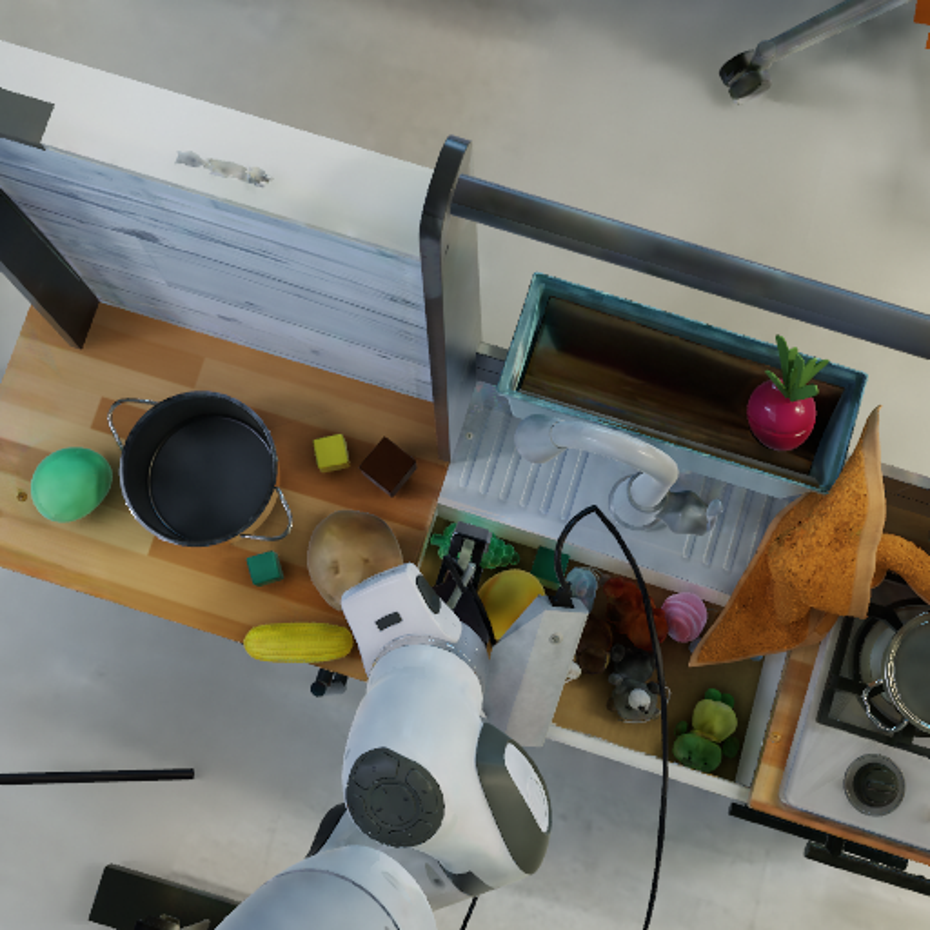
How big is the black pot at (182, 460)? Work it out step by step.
Physical size ≈ 12.9 cm
Edge pixels: (120, 477), (277, 461)
Size in the image = √((277 - 120)² + (477 - 461)²) = 158 px
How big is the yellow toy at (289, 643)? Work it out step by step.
Physical size ≈ 9.0 cm
Edge pixels: (243, 643), (351, 643)
Size in the image = 351 - 243 = 108 px
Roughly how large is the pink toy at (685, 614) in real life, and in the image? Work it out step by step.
Physical size ≈ 4.2 cm
Edge pixels: (680, 594), (692, 639)
Size in the image = √((692 - 680)² + (639 - 594)²) = 47 px
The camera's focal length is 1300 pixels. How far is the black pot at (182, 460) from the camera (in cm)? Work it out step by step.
Distance from the camera = focal length · physical size / size in the image = 1300 · 12.9 / 158 = 106.1 cm
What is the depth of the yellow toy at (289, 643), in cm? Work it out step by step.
Distance from the camera = focal length · physical size / size in the image = 1300 · 9.0 / 108 = 108.3 cm
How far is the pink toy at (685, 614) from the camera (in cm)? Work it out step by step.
Distance from the camera = focal length · physical size / size in the image = 1300 · 4.2 / 47 = 116.2 cm
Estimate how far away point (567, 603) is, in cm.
100.3
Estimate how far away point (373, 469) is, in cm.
109.7
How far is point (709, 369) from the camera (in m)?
1.003
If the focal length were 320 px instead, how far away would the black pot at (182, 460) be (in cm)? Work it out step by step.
Distance from the camera = focal length · physical size / size in the image = 320 · 12.9 / 158 = 26.1 cm
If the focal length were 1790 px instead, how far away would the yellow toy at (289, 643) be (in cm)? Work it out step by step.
Distance from the camera = focal length · physical size / size in the image = 1790 · 9.0 / 108 = 149.2 cm
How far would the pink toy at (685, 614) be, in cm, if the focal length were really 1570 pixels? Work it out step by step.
Distance from the camera = focal length · physical size / size in the image = 1570 · 4.2 / 47 = 140.3 cm
